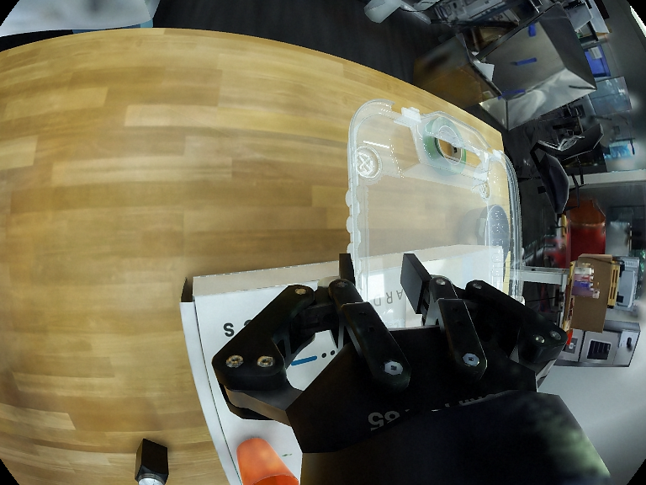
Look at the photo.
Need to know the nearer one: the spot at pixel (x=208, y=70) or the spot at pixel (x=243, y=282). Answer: the spot at pixel (x=243, y=282)
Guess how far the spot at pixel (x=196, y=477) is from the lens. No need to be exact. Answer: roughly 24 centimetres
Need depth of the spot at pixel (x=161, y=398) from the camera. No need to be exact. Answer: roughly 24 centimetres
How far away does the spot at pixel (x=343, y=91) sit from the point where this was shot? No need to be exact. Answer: roughly 34 centimetres
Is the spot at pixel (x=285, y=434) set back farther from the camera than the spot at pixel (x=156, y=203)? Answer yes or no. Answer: no
